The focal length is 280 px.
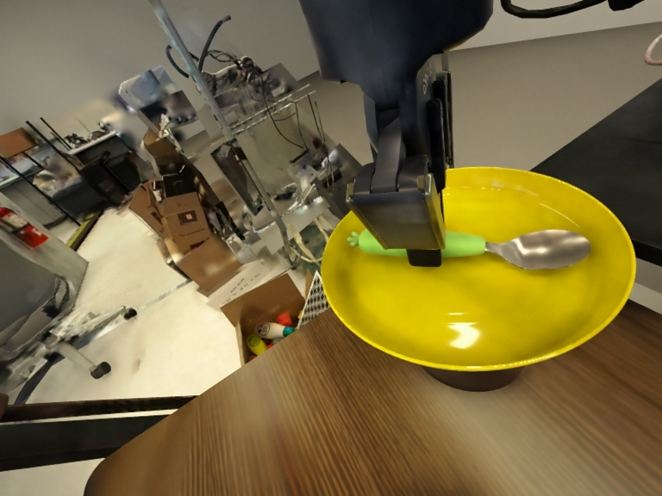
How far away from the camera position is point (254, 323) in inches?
43.27

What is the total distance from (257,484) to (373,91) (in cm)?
25.9

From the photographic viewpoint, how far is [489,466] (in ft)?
0.56

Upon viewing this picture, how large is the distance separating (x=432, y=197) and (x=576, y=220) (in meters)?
0.15

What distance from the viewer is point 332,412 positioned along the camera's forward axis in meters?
0.22

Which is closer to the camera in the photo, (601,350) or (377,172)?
(377,172)

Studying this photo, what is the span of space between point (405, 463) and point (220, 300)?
57.12 inches

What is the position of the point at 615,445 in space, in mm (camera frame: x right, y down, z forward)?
(161, 112, 160)

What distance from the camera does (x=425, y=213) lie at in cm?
11.0

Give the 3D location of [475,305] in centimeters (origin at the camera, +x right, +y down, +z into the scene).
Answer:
(8.7, 3.5, 17.0)

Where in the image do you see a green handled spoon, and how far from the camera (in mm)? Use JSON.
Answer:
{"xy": [562, 243], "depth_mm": 174}

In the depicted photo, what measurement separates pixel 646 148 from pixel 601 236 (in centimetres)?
19.9

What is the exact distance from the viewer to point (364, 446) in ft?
0.65

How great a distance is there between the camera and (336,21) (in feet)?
0.33

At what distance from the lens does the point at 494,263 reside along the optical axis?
187 mm

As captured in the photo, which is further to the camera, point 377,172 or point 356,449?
point 356,449

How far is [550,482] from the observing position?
0.517 ft

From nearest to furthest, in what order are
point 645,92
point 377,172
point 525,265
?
point 377,172, point 525,265, point 645,92
